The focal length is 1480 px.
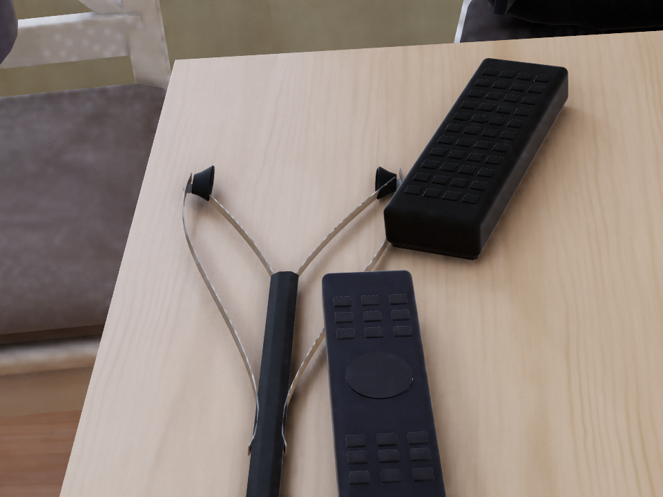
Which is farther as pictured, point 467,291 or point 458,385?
point 467,291

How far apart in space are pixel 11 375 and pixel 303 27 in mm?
778

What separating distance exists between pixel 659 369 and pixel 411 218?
0.507ft

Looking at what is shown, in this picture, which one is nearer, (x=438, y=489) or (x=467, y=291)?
(x=438, y=489)

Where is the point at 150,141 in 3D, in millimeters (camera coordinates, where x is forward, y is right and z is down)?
(1387, -169, -101)

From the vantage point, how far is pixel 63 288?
4.004 ft

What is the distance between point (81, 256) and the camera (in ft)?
4.09

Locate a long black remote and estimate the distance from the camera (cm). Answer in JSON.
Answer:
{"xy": [379, 377], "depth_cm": 67.5}

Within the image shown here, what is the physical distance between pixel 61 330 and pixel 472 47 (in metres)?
0.45

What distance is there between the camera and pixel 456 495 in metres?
0.65

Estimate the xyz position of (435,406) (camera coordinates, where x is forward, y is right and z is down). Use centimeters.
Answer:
(69.6, 4.9, 7.5)

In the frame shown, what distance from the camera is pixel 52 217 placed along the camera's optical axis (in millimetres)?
1292

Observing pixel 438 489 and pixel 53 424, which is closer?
pixel 438 489

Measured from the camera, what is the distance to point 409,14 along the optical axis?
185.9 centimetres

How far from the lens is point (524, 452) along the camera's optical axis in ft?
2.19

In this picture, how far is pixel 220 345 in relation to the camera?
747 millimetres

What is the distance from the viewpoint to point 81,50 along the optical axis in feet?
4.85

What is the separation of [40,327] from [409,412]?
61.2cm
